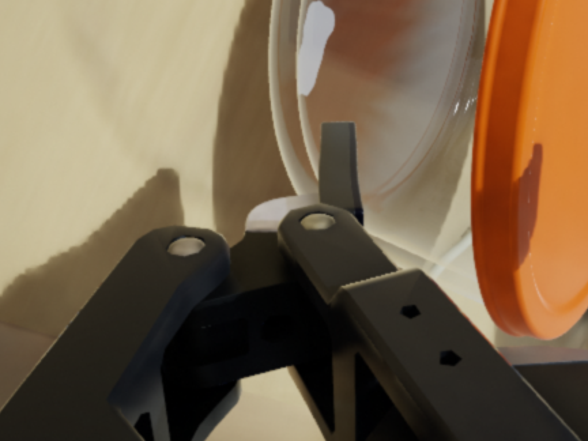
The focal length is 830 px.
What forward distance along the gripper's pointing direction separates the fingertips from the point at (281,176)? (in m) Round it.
0.05
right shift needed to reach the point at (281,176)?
no
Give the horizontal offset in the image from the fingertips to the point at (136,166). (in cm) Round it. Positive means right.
-7
